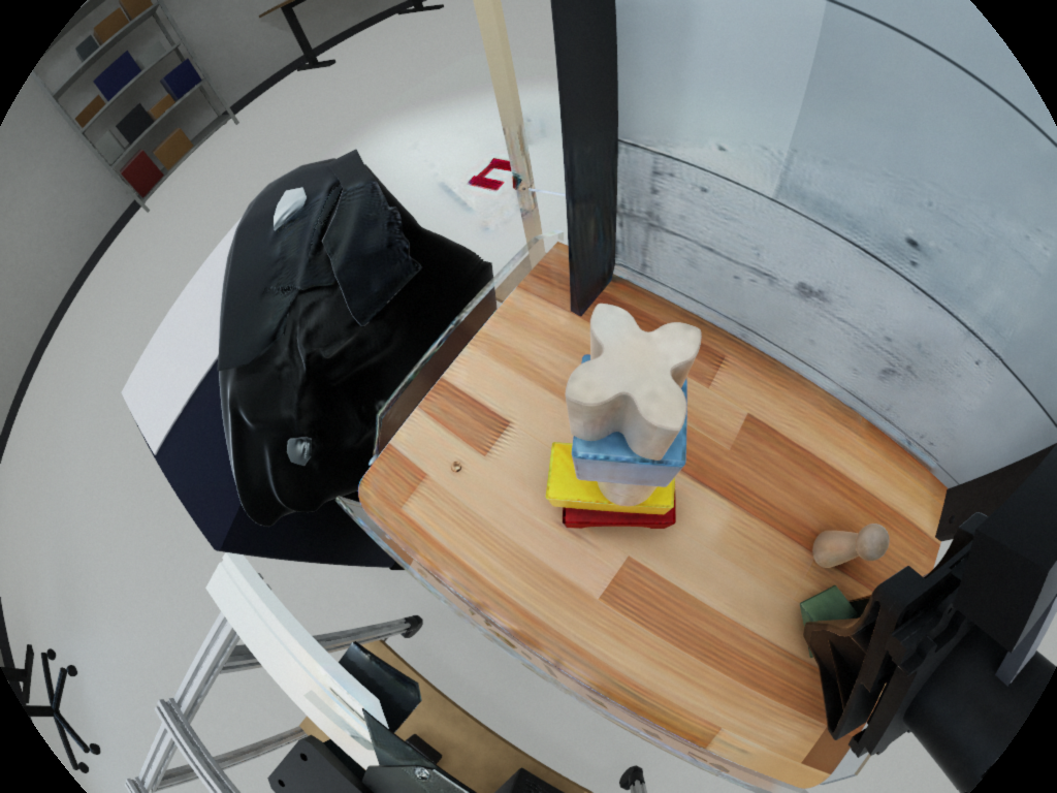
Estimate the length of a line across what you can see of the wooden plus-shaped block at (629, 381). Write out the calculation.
Actual span ≈ 2.3 cm
Edges: (576, 368), (684, 395)
Apparent span = sqrt((684 - 576)^2 + (395 - 368)^2) = 111 px
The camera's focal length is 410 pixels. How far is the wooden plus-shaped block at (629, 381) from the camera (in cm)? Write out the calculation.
Distance = focal length * actual span / apparent span = 410 * 2.3 / 111 = 8.5 cm
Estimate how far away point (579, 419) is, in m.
0.089
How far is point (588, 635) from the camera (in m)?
0.208
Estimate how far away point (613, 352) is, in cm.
8.3
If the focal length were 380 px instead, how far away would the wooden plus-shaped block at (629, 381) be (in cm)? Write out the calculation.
Distance = focal length * actual span / apparent span = 380 * 2.3 / 111 = 7.9 cm
